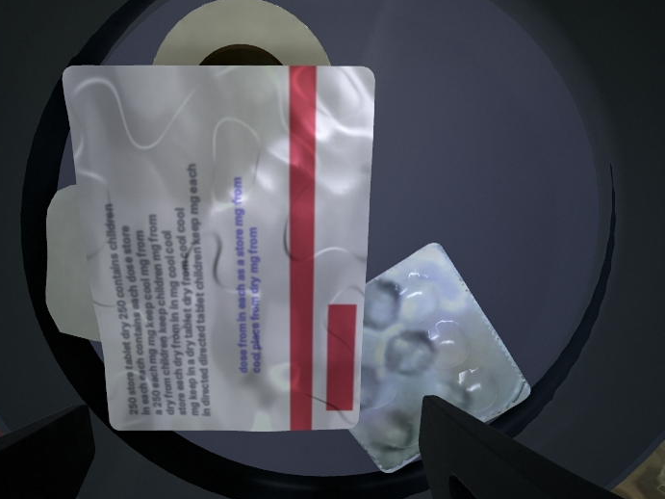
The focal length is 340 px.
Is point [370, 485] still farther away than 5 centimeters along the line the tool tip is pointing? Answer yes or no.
No
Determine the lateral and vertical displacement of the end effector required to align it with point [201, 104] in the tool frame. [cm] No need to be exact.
Left: 1 centimeter / up: 7 centimeters
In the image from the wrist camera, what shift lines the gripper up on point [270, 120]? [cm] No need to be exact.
Right: 0 centimeters / up: 7 centimeters
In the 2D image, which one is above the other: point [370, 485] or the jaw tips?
The jaw tips
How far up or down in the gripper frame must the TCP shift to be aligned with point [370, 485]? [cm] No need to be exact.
Down: 6 centimeters
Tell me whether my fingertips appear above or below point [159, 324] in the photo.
Below
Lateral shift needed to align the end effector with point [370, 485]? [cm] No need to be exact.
Right: 4 centimeters
